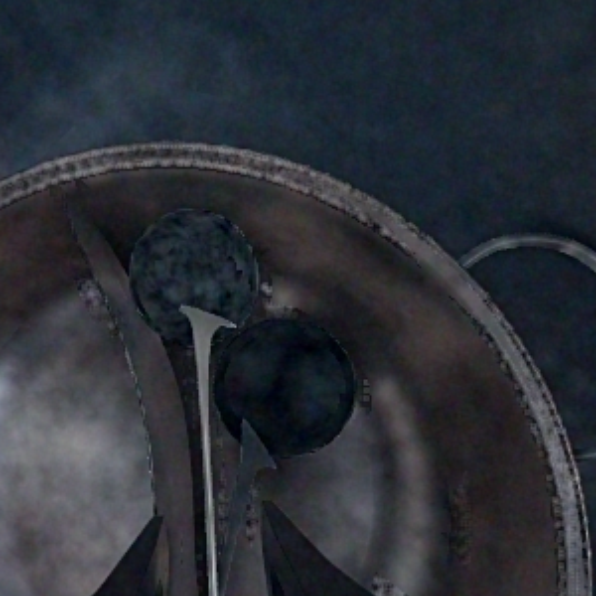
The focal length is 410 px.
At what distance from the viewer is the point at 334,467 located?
204mm

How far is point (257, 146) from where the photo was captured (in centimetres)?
23.7

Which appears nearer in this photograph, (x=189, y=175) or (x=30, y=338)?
(x=189, y=175)

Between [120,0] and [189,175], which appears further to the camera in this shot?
[120,0]

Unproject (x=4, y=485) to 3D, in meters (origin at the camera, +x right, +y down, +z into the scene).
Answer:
(-0.164, 0.105, 0.187)

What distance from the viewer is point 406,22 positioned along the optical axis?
0.508ft

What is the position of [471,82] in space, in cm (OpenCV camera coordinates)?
(5.1, -6.4, 15.2)

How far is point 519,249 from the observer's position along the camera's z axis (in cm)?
18.3

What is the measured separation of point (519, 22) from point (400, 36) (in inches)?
1.55

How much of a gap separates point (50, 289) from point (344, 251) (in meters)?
0.15

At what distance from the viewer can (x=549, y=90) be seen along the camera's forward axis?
138mm

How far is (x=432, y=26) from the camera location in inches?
5.89

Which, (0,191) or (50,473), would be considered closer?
(0,191)

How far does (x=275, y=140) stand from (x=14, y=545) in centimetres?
26.2

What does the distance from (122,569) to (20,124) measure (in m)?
0.23

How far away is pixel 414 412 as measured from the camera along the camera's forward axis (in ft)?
0.67

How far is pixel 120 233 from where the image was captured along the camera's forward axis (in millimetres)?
197
